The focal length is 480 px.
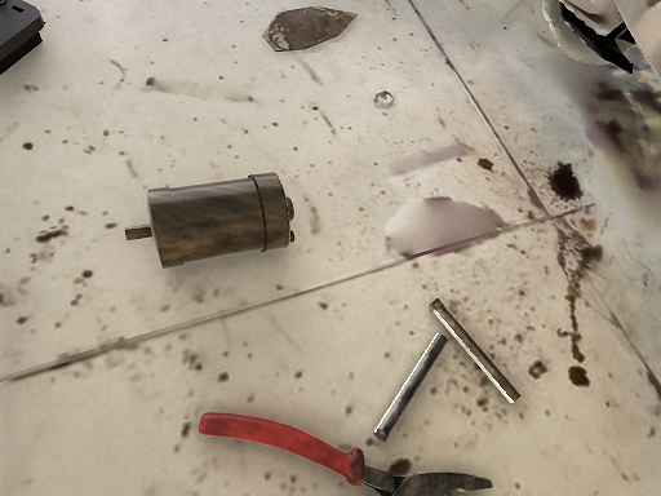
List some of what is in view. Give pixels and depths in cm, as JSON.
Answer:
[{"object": "metal pin", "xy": [427, 359], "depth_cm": 31.6}, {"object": "red handled pliers", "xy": [242, 429], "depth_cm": 27.0}, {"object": "motor casing", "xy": [245, 216], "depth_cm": 29.6}, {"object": "flat pointed scrap", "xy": [284, 32], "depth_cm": 44.7}]

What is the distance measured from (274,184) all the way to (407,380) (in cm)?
15.4

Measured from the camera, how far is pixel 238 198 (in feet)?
0.974

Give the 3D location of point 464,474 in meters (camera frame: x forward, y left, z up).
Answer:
(0.282, -0.079, -0.134)

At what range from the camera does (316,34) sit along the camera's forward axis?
455 mm

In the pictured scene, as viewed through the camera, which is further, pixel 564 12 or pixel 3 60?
pixel 564 12

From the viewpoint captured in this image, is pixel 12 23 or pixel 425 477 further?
pixel 12 23

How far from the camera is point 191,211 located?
0.287 meters

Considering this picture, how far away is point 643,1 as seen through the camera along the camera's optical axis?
32.1cm

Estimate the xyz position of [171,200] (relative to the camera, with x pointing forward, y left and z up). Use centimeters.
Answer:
(28.7, 9.6, 2.8)

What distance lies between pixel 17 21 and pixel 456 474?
1.470 ft

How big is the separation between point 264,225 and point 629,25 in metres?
0.290

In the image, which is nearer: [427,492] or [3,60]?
[427,492]

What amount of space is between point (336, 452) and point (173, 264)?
14.9cm

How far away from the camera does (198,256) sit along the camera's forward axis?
299 millimetres

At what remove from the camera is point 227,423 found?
27.0 cm

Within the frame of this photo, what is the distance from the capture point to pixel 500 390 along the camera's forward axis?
322mm

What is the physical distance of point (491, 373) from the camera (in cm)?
32.2
